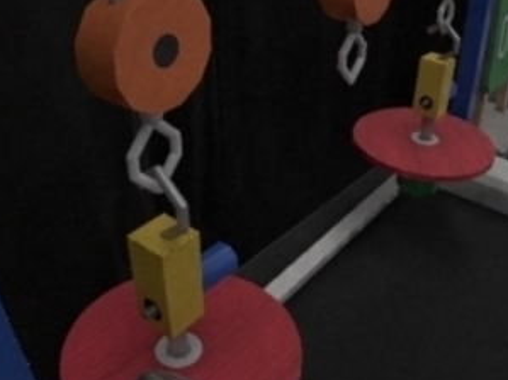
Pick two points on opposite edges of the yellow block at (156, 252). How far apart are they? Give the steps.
Physical span ≈ 3.0 cm
Endpoints: (130, 256), (200, 246)
Span in the image = √((200 − 130)² + (256 − 246)²) = 71 px
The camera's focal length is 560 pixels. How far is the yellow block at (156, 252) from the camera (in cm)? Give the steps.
Depth = focal length × physical span / span in the image = 560 × 3.0 / 71 = 23.7 cm
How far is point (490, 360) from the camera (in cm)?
38.5
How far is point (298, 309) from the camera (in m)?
0.417
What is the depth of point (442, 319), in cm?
41.6
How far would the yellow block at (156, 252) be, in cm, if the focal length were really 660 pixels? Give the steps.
Depth = focal length × physical span / span in the image = 660 × 3.0 / 71 = 27.9 cm
